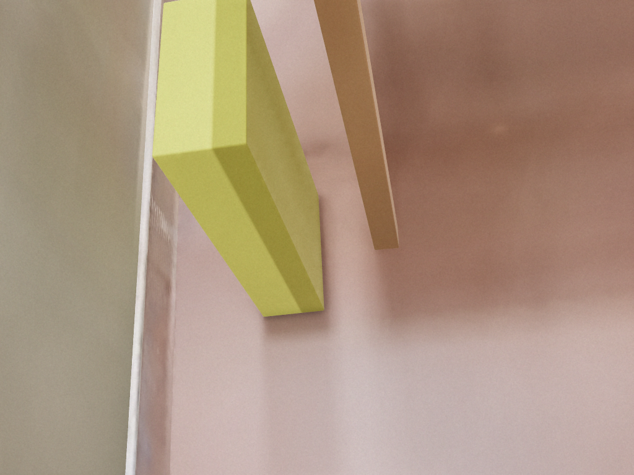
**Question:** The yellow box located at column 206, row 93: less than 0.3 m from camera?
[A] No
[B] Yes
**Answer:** [A] No

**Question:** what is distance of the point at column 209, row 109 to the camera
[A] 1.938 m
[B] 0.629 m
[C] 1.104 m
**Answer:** [B] 0.629 m

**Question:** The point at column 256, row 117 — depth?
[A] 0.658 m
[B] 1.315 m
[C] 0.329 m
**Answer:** [A] 0.658 m

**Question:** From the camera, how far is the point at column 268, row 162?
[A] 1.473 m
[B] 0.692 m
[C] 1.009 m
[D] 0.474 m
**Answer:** [B] 0.692 m

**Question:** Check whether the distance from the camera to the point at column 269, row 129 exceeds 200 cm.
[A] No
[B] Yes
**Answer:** [A] No

